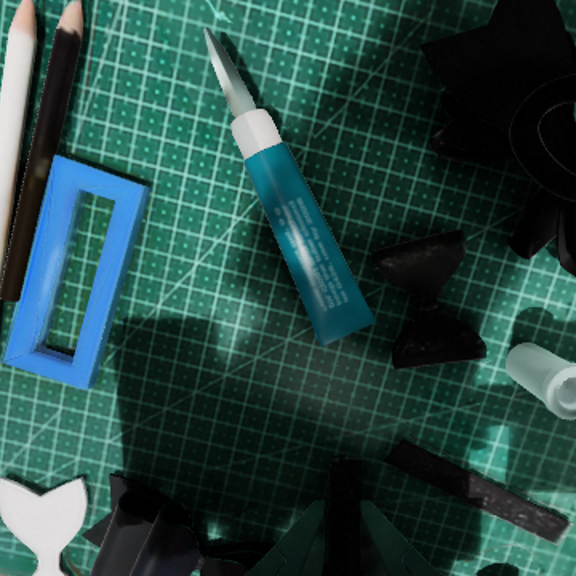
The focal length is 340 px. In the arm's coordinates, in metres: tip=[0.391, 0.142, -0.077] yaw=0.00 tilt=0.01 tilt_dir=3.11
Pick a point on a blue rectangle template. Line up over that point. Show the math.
Blue rectangle template: at (28, 332)
Spot straight below the gripper: (344, 492)
Offset right in the image ≈ -0.118 m
Offset up in the image ≈ 0.069 m
Image right, in the arm's axes = (cos(yaw), sin(yaw)) = (cos(0.00), sin(0.00)) = (1.000, 0.000)
Image up, in the arm's axes = (-sin(yaw), cos(yaw)) = (0.000, 1.000)
Move = offset right × image right + offset up × image up = -0.118 × (1.000, 0.000) + 0.069 × (0.000, 1.000) = (-0.118, 0.069) m
Goal = tip + move = (0.391, 0.142) + (-0.118, 0.069) = (0.273, 0.211) m
Distance to move = √((-0.118)² + 0.069²) = 0.137 m
Lined up before moving (within 0.02 m)? 0.137 ≥ 0.02, so no
